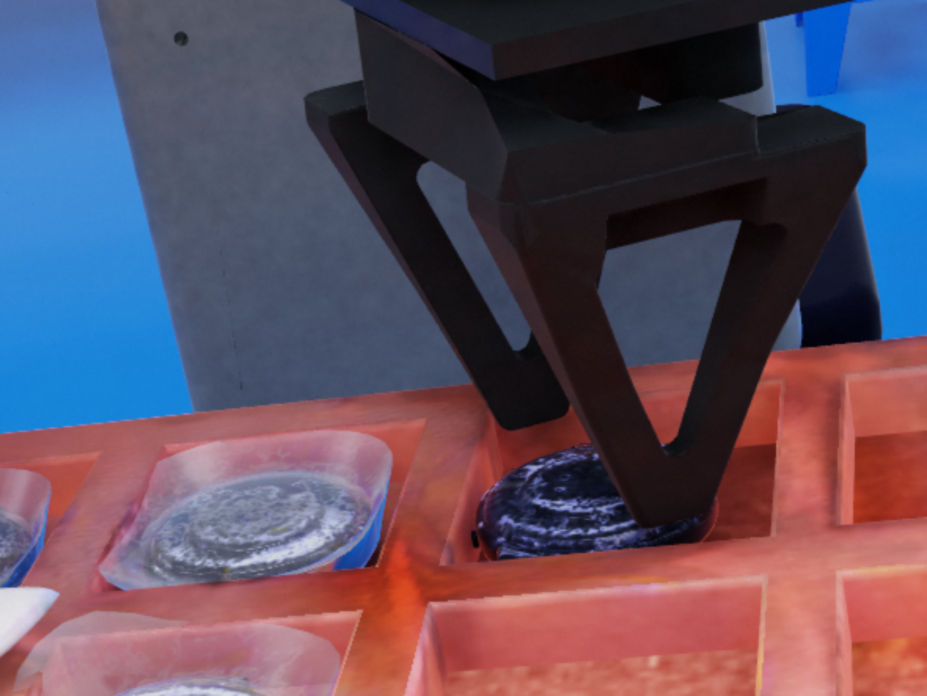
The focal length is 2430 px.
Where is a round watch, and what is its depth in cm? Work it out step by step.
Pixel: (282, 478)
Opposite edges: (135, 518), (386, 494)
Apparent size = √((386 - 135)² + (518 - 494)²) = 252 px
True size ≈ 5.4 cm
Distance from the camera = focal length × true size / apparent size = 2430 × 5.4 / 252 = 52.1 cm
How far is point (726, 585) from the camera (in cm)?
42.8
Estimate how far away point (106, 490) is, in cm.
50.7
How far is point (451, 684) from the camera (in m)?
0.439
